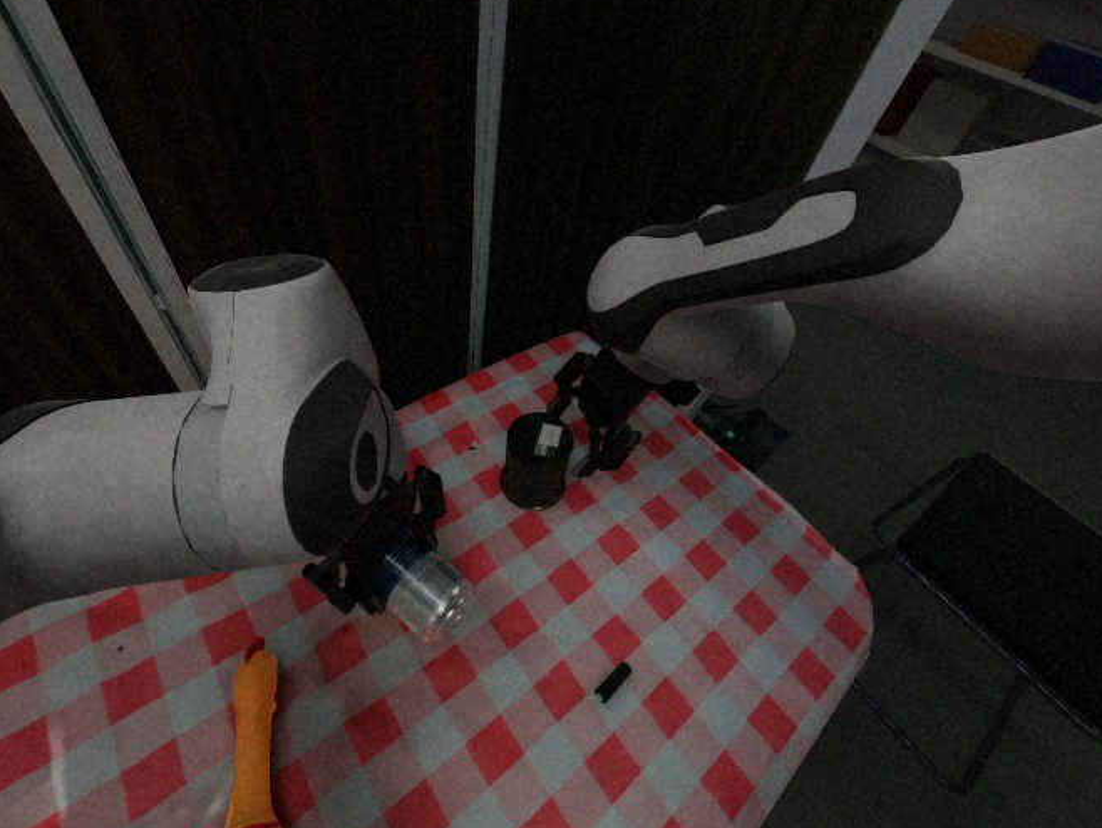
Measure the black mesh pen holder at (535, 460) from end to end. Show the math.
Real size ≈ 12.9 cm
Edges: (526, 509), (545, 412)
Apparent size = sqrt((545 - 526)^2 + (509 - 412)^2) = 99 px
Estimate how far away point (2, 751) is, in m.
0.417
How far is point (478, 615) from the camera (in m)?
0.549
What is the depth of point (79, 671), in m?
0.458
